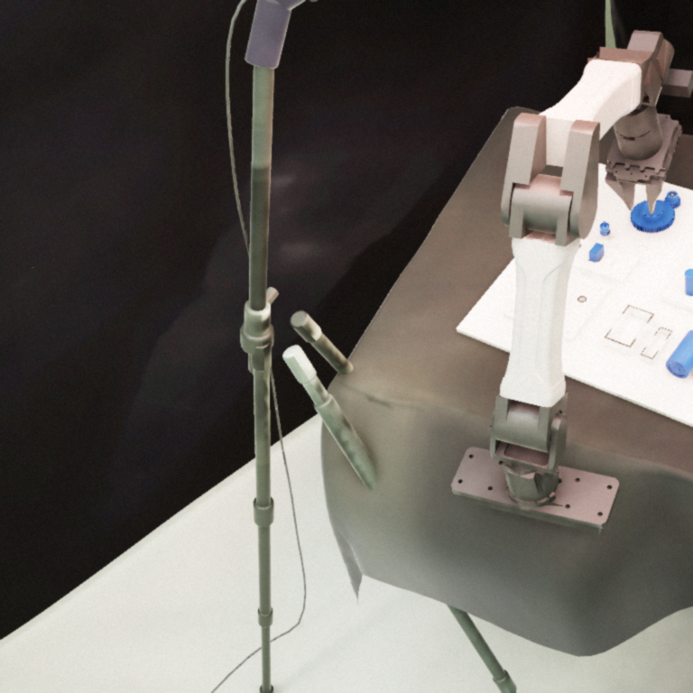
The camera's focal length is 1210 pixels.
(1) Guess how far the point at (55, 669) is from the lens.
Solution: Estimated at 2.37 meters.
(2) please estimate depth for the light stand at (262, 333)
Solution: Depth: 1.57 meters.
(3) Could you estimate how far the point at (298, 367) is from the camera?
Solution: I'd say 1.56 meters.
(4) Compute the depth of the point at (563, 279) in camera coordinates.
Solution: It's about 1.35 meters away.
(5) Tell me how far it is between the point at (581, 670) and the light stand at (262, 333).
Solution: Looks like 0.96 meters.
